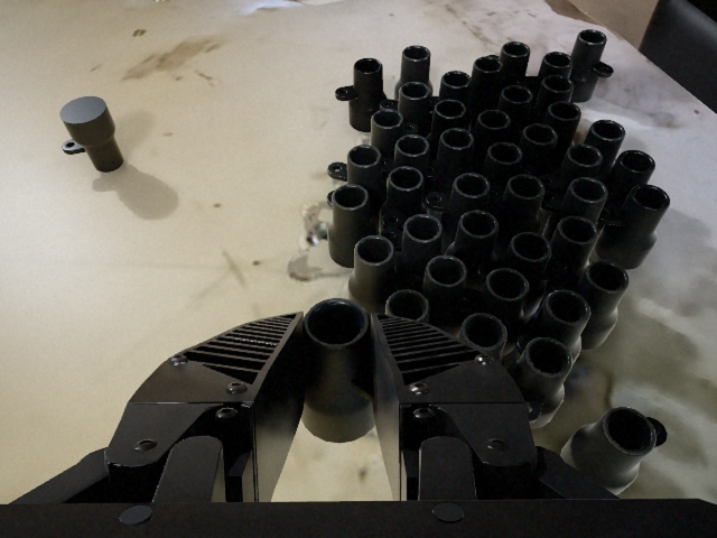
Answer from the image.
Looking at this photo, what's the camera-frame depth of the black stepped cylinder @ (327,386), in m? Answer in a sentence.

The range from the camera to the black stepped cylinder @ (327,386) is 0.151 metres.

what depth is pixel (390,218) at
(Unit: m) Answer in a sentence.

Along the camera's viewing axis, pixel (390,218) is 0.280 metres out.

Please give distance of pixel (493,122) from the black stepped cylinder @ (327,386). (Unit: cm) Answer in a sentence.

Pixel (493,122) and the black stepped cylinder @ (327,386) are 21.8 centimetres apart.

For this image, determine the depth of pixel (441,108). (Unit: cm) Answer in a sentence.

The depth of pixel (441,108) is 31.6 centimetres.

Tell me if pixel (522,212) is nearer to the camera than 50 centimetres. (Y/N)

Y

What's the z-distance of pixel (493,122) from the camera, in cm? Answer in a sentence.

The z-distance from the camera to pixel (493,122) is 31.3 centimetres.

